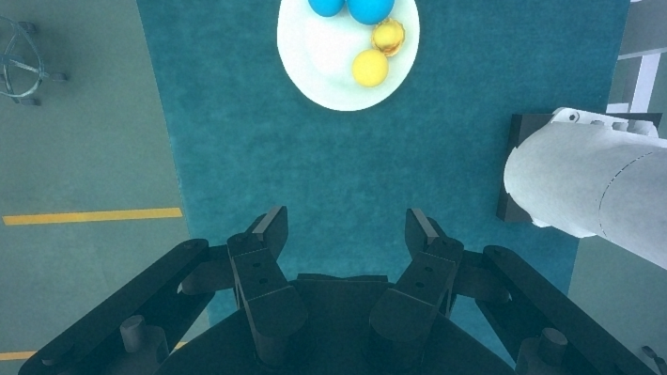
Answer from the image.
What's the planar correction from the current tool axis to the point at (411, 90)? right: 9.2 centimetres and up: 9.0 centimetres
Find the gripper-frame vertical offset from the pointing axis to the large blue ball at (365, 6). up: 18.3 centimetres
Need depth of the point at (411, 90) from the camera. 39.0 centimetres
